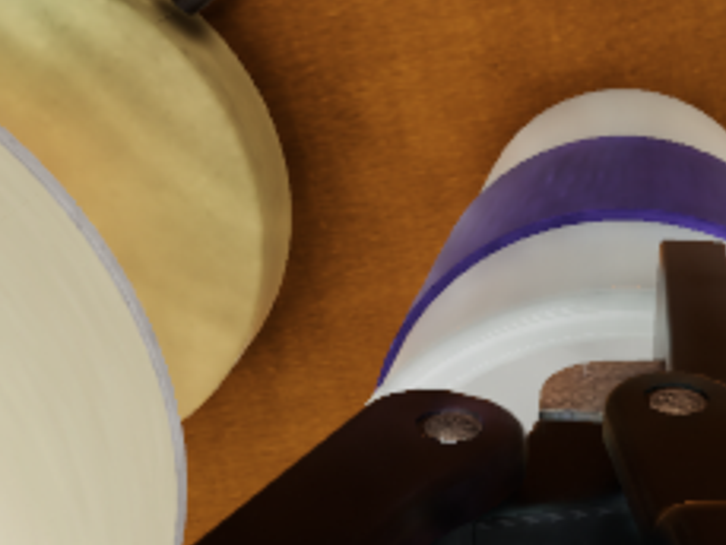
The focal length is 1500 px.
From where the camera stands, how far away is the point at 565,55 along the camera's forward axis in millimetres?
343

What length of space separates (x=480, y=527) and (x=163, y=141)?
0.23 metres

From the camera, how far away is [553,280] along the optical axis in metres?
0.21

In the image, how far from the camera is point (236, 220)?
33.7cm

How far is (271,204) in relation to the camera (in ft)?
1.13

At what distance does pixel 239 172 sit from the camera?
1.093 ft

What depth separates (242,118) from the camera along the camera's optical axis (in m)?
0.34

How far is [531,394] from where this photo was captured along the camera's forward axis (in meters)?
0.33

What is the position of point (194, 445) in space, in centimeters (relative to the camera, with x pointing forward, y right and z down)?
(39.2, -4.2, 4.4)

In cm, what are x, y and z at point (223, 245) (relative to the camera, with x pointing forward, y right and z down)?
(34.0, -3.0, -0.6)

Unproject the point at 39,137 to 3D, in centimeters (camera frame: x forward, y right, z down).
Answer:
(34.0, -6.9, -2.9)

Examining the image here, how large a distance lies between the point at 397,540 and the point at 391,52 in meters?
0.25

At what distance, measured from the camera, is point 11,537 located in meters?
0.19

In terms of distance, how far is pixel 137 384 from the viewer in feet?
0.75

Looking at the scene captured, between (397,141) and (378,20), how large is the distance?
2.8 centimetres
